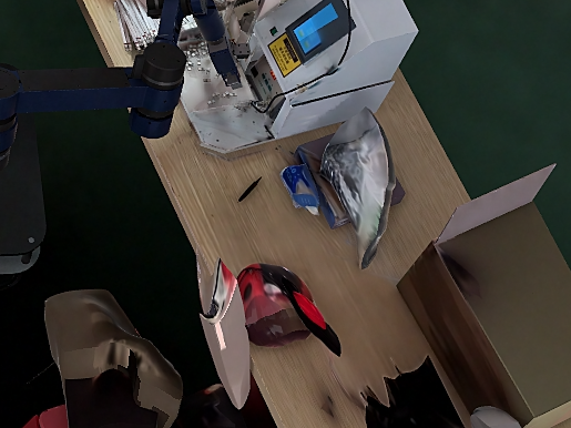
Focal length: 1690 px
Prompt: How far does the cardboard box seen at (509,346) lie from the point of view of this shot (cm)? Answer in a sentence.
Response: The camera is separated from the cardboard box seen at (509,346) by 316 centimetres.

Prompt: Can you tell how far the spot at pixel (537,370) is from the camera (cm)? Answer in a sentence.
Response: The photo places the spot at pixel (537,370) at a depth of 315 centimetres.

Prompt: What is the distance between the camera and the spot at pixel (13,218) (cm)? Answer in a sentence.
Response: Seen from the camera, the spot at pixel (13,218) lies at a depth of 365 centimetres.

